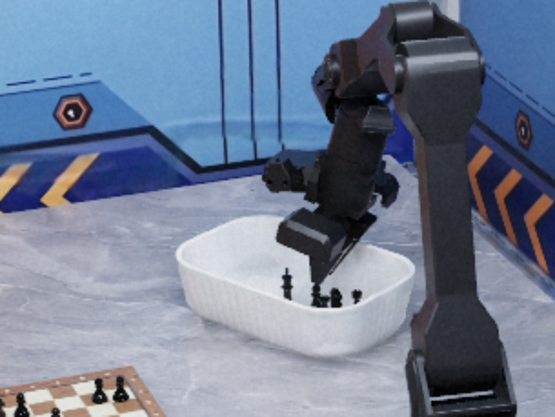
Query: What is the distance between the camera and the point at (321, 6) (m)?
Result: 2.73 meters.
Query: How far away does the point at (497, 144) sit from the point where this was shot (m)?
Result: 2.68 meters.
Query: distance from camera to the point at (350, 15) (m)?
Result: 2.75 meters.
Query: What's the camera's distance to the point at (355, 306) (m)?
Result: 2.27 meters.
